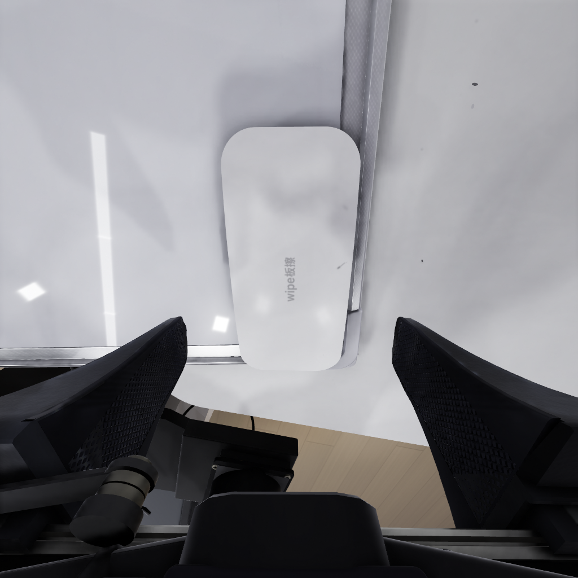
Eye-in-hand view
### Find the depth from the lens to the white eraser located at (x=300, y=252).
11.8 centimetres.

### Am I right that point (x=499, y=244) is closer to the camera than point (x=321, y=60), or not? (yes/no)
No.

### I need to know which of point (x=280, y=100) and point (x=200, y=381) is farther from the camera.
Point (x=200, y=381).

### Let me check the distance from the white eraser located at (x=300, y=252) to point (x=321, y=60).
8.5 centimetres.

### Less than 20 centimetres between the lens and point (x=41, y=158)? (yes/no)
Yes.

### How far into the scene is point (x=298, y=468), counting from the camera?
153.6 centimetres.

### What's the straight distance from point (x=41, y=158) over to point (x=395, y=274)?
21.1 centimetres.

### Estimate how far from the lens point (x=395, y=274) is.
17.1 centimetres.

